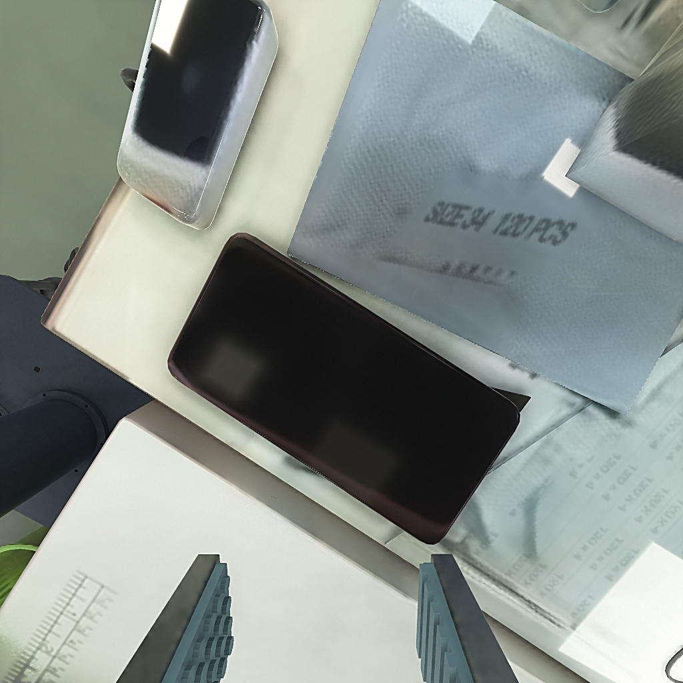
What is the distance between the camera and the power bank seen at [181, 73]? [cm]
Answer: Around 11.4 cm.
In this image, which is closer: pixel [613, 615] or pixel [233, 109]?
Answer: Pixel [233, 109], by the look of it.
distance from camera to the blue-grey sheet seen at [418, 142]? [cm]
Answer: I'd estimate 13.2 cm.
